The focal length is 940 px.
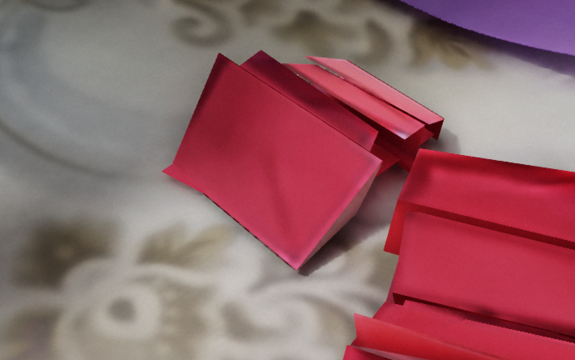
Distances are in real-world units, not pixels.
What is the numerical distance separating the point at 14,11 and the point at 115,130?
6.8cm

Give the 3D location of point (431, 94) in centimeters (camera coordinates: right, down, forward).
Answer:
(4.8, -2.8, 31.3)

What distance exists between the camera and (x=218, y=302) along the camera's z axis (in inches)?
9.69

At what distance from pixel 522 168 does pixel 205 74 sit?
0.120 meters

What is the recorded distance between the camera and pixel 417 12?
0.344 metres

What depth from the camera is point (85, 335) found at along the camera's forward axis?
23.5 cm

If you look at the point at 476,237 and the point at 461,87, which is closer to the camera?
the point at 476,237

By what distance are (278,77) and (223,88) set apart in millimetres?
16

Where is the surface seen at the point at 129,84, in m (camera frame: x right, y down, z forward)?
(-0.051, -0.031, 0.301)

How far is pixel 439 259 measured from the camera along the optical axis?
23.1 centimetres

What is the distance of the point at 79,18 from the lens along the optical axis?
1.053ft

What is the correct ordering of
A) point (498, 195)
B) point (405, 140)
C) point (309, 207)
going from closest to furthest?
point (498, 195), point (309, 207), point (405, 140)

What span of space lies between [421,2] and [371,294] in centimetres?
13.0

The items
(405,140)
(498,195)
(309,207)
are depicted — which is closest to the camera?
(498,195)

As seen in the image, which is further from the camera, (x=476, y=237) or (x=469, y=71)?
(x=469, y=71)

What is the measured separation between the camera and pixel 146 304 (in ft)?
0.799

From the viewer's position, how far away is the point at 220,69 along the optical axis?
0.272m

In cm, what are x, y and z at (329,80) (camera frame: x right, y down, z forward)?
(1.2, -3.0, 27.9)

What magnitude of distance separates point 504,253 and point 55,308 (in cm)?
11.4

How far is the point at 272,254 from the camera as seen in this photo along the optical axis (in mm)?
259

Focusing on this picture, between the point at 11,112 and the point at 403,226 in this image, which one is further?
the point at 11,112

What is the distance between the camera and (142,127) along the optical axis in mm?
288

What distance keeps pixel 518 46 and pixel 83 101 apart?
15.4cm
